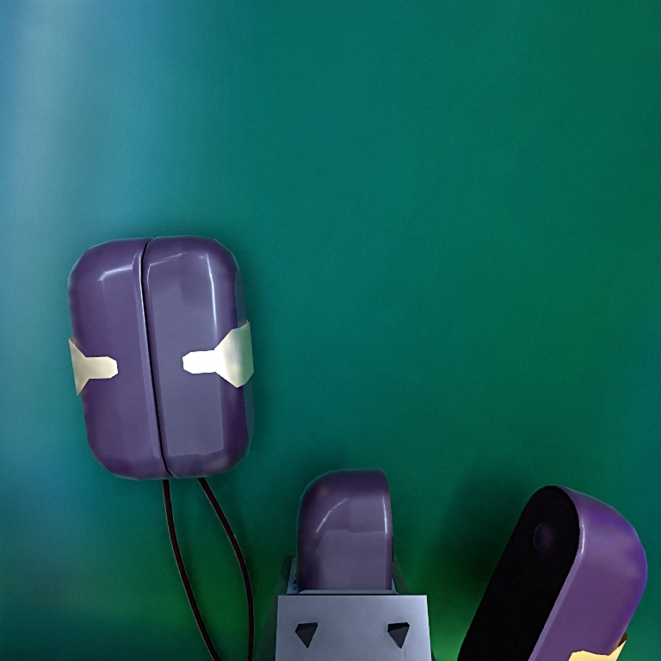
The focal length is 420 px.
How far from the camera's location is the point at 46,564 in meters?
0.21

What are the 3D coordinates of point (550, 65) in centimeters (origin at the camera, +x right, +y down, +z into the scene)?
(9.4, -11.3, 18.1)

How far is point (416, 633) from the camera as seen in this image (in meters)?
0.07

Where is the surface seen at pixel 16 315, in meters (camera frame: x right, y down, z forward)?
(-0.145, -0.007, 0.196)

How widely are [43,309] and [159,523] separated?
0.384 ft

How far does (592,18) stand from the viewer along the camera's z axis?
0.18m

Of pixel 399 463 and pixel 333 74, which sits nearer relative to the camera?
pixel 333 74

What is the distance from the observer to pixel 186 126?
7.27 inches

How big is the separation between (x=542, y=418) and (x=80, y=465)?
0.23m

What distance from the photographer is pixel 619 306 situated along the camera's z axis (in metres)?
0.20

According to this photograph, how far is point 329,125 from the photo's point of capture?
0.605ft

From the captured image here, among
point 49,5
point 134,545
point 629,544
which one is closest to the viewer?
point 629,544

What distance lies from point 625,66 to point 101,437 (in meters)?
0.27

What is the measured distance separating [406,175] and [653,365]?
146 millimetres

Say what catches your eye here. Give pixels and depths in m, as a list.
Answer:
- purple plastic gadget (340, 509): 0.140 m

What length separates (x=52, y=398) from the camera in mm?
202

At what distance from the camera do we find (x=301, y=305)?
7.70 inches
